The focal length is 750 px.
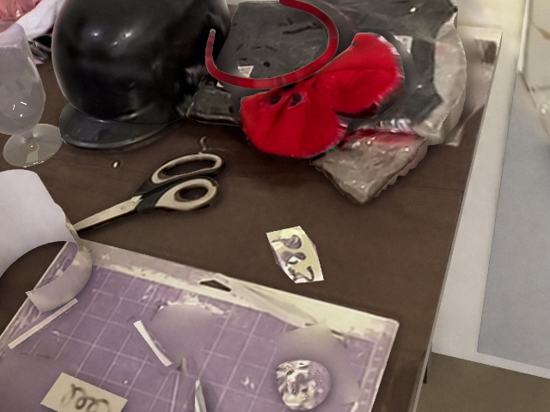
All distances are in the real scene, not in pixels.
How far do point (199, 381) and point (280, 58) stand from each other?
1.206ft

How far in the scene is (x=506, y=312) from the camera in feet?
4.111

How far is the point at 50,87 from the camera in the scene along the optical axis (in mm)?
886

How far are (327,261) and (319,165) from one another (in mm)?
102

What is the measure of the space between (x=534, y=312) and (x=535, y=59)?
51.9 cm

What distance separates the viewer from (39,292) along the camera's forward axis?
2.117 feet

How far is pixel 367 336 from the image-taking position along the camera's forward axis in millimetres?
605

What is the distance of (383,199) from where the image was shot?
0.701 m

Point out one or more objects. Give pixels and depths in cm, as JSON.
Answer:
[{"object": "curled white sheet", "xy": [14, 212], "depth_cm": 68.1}, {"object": "red bow headband", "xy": [328, 93], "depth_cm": 72.3}, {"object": "clear goblet", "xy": [6, 91], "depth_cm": 72.1}, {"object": "crumpled silver waste", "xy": [297, 384], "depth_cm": 57.5}, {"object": "clear bag", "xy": [381, 155], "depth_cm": 71.4}]

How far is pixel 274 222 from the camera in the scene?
0.701m

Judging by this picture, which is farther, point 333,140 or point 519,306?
point 519,306

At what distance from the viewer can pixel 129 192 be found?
753mm

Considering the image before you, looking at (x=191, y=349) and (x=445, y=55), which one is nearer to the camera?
(x=191, y=349)

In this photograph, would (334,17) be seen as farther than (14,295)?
Yes

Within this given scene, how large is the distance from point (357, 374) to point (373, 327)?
4.4cm

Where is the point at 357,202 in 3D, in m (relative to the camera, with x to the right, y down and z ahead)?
(0.077, -0.004, 0.698)

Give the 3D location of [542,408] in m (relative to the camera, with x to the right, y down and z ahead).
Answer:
(0.481, 0.365, 1.340)

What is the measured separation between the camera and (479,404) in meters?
1.362
